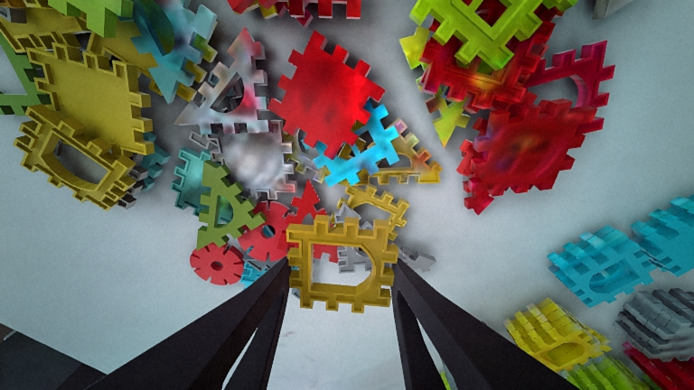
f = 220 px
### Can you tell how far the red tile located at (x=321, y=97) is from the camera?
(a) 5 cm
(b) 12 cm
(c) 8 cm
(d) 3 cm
b

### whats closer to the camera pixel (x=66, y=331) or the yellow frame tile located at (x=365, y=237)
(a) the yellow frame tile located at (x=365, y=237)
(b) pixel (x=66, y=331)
a

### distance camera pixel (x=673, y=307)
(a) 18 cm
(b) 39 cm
a

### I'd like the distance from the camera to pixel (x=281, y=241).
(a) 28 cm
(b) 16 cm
b

